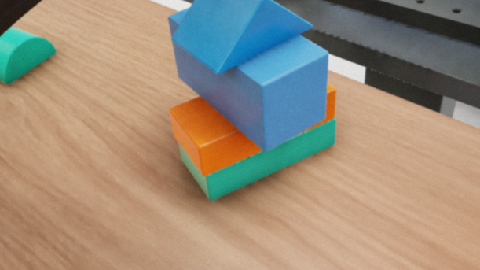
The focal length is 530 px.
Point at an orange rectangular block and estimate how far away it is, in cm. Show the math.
Pixel: (200, 133)
Opposite edges: (187, 101), (232, 163)
Span in pixels = √((232 − 187)² + (163 − 101)²) = 77 px
Physical span ≈ 3.1 cm
Depth = focal length × physical span ÷ span in pixels = 530 × 3.1 ÷ 77 = 21.3 cm
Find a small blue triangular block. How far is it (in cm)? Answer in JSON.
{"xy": [218, 11], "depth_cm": 17.5}
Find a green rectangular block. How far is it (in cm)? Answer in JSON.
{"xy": [225, 176], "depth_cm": 20.5}
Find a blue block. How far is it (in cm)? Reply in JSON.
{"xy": [263, 94], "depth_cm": 16.7}
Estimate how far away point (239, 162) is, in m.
0.205
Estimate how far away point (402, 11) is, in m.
0.367
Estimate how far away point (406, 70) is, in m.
0.344
